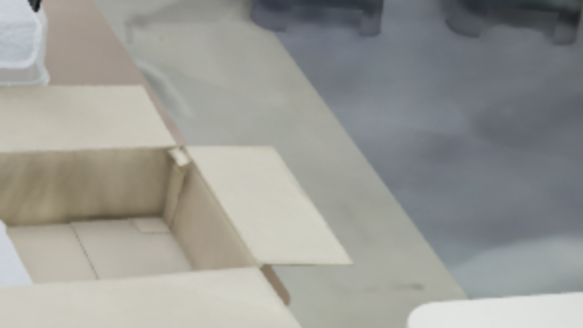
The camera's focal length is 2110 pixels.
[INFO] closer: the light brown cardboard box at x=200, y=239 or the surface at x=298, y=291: the light brown cardboard box at x=200, y=239
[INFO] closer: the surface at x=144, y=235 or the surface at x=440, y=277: the surface at x=144, y=235
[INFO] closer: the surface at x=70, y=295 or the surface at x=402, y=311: the surface at x=70, y=295
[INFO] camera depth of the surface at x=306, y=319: 4.05 meters
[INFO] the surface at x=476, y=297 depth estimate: 4.25 meters
